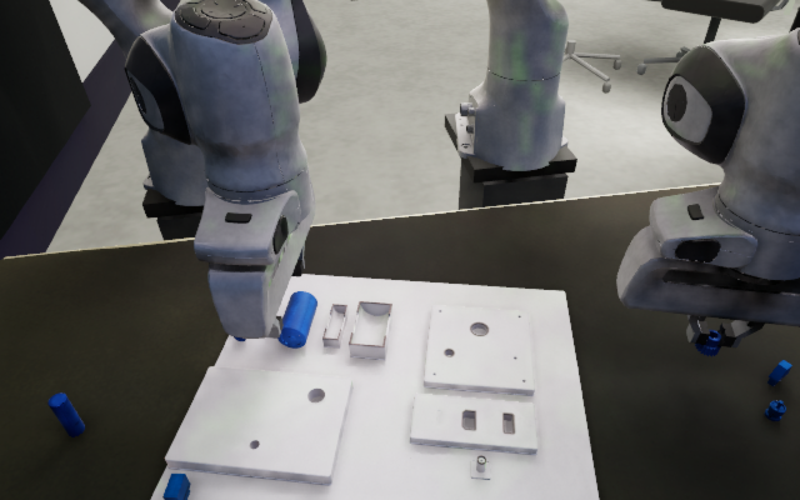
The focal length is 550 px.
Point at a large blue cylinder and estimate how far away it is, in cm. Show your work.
Location: (299, 331)
Opposite edges: (289, 347), (306, 292)
Size in pixels = sqrt((306 - 289)**2 + (347 - 292)**2) = 58 px
Actual size ~ 6.4 cm
Distance = focal length * actual size / size in pixels = 550 * 6.4 / 58 = 60.7 cm
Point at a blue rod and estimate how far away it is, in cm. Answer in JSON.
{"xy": [59, 406], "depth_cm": 50.6}
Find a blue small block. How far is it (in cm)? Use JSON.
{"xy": [175, 493], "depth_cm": 45.5}
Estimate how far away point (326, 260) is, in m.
0.735
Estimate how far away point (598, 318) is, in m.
0.644
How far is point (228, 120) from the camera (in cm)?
40.9
